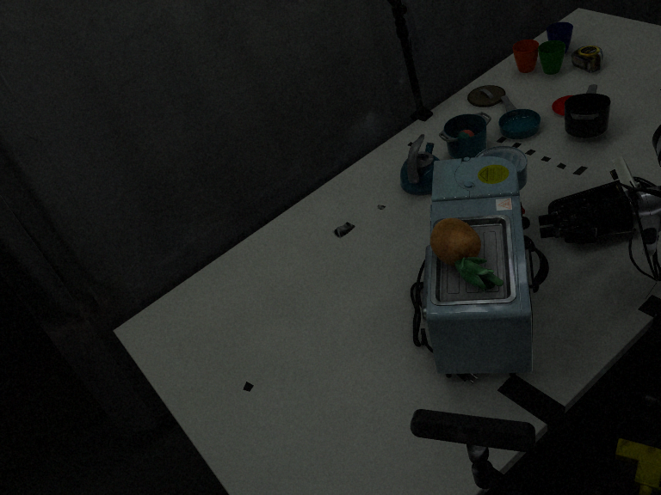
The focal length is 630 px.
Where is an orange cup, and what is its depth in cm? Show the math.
Pixel: (529, 54)
Edge pixels: (525, 39), (525, 73)
Span in pixels = 73 − 39 = 34 px
Actual span ≈ 10.4 cm
Distance = focal length × actual span ÷ span in pixels = 630 × 10.4 ÷ 34 = 192.7 cm
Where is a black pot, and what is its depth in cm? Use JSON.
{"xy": [587, 119], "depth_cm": 159.1}
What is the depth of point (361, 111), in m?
2.156
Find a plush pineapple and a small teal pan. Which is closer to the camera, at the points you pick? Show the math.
Plush pineapple: at (450, 232), depth ≈ 115.4 cm
Small teal pan: at (525, 119), depth ≈ 179.0 cm
Compare the depths: 115.4 < 179.0
Closer to the camera: plush pineapple
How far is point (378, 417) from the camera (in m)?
1.236
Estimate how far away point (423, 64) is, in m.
2.244
